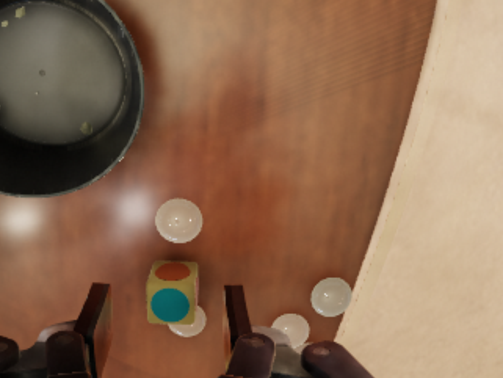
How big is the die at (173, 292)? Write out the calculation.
Real size: about 2.1 cm
Endpoints: (145, 292), (197, 292)
Size in pixels = 197 - 145 = 52 px
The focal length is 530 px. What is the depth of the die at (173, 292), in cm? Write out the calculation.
Distance = focal length * real size / size in pixels = 530 * 2.1 / 52 = 21.4 cm
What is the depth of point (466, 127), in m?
0.21
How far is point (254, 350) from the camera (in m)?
0.14
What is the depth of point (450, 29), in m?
0.20
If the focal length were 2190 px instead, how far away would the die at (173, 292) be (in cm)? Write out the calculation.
Distance = focal length * real size / size in pixels = 2190 * 2.1 / 52 = 88.4 cm
